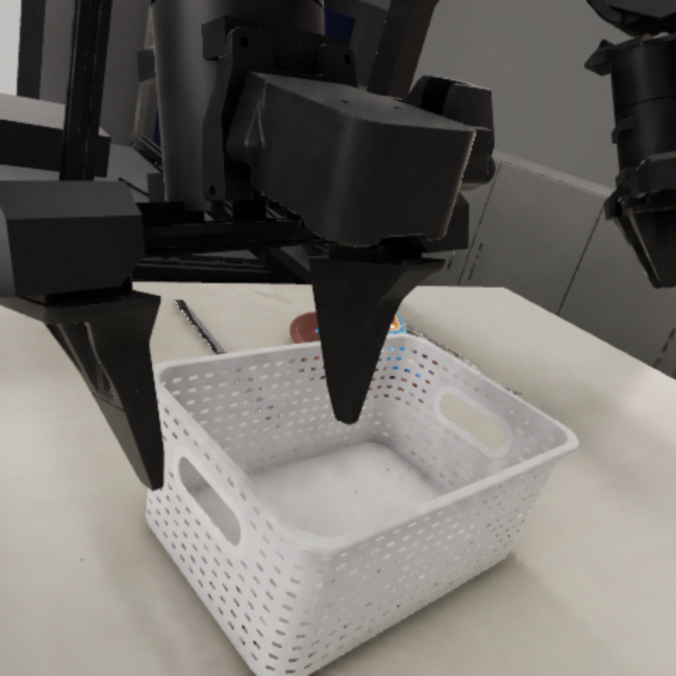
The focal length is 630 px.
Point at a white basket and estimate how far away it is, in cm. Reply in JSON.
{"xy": [321, 545], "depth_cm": 23.3}
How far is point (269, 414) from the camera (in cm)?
39.5
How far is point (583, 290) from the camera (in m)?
2.039
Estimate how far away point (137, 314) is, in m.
0.175
